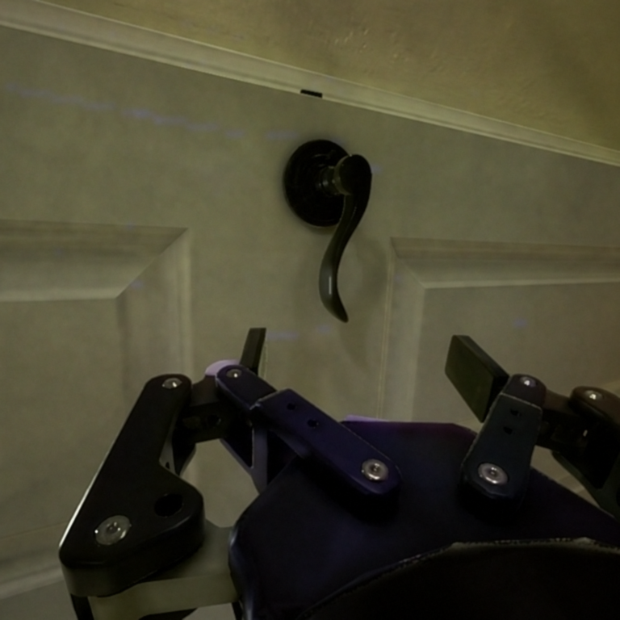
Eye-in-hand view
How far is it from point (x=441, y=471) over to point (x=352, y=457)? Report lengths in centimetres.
2.4cm
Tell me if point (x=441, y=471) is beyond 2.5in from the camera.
Yes
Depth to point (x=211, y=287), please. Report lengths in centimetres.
25.0cm
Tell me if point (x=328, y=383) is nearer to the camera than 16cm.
No
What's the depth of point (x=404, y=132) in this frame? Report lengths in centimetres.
29.2cm
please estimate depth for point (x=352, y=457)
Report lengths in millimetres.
74mm
